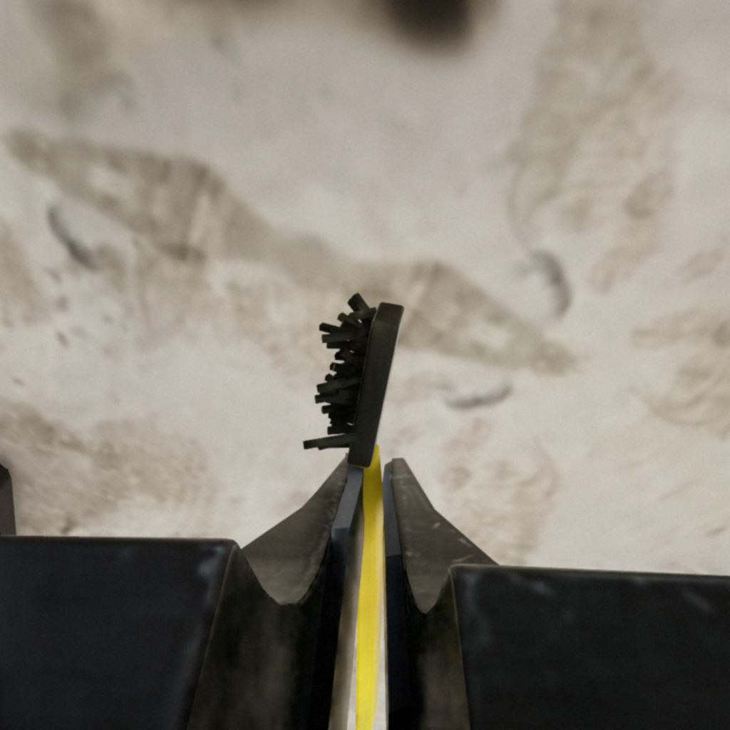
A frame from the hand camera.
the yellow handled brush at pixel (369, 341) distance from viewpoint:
11.5 cm
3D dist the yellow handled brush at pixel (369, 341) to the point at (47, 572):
8.6 cm
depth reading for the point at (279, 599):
6.4 cm
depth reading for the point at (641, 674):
2.9 cm
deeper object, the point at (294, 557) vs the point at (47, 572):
The point at (294, 557)
